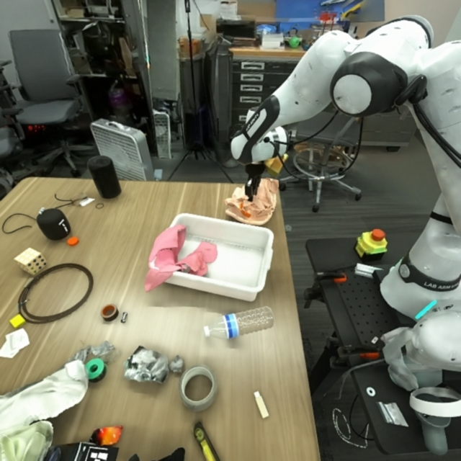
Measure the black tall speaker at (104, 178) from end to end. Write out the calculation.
Real size ≈ 18.3 cm
Edge pixels: (97, 156), (111, 198)
Size in the image = √((111 − 97)² + (198 − 156)²) = 44 px
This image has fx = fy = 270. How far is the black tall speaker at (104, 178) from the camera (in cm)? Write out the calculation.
Distance = focal length × real size / size in the image = 270 × 18.3 / 44 = 112.3 cm
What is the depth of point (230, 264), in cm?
96.1
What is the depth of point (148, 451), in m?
0.596
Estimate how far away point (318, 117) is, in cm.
223.8
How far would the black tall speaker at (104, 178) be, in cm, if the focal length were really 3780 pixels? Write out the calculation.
Distance = focal length × real size / size in the image = 3780 × 18.3 / 44 = 1572.1 cm
